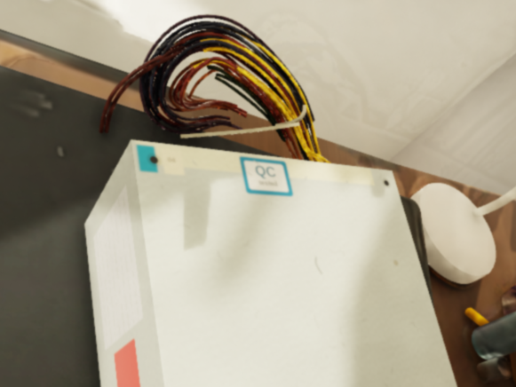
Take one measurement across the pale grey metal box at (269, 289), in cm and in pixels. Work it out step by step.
Real span ~ 17.4 cm
Edge pixels: (96, 340), (415, 247)
Apparent span = sqrt((415 - 96)**2 + (340 - 247)**2) = 332 px
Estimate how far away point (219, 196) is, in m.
0.236
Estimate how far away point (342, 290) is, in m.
0.254
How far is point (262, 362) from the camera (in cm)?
21.6
